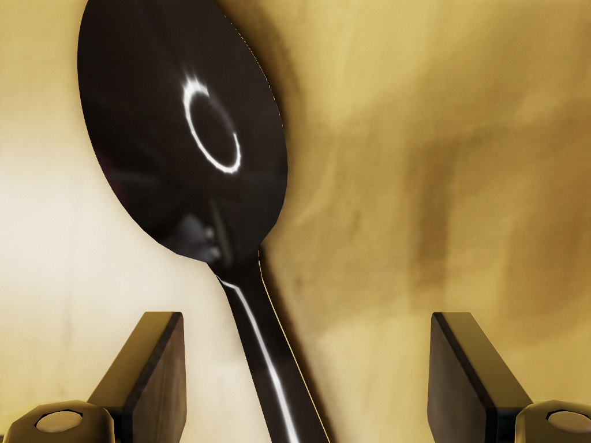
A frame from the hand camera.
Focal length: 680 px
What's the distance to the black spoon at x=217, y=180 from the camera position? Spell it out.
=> One hundred thirty-two millimetres.
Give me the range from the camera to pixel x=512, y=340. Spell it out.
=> One hundred forty-three millimetres.
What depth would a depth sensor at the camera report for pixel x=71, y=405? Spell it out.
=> Eighty-two millimetres.
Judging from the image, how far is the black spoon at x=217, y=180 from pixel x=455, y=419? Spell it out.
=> Sixty-two millimetres.
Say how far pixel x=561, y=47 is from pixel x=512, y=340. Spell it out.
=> Fifty-nine millimetres.
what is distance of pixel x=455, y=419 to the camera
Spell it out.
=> One hundred three millimetres.
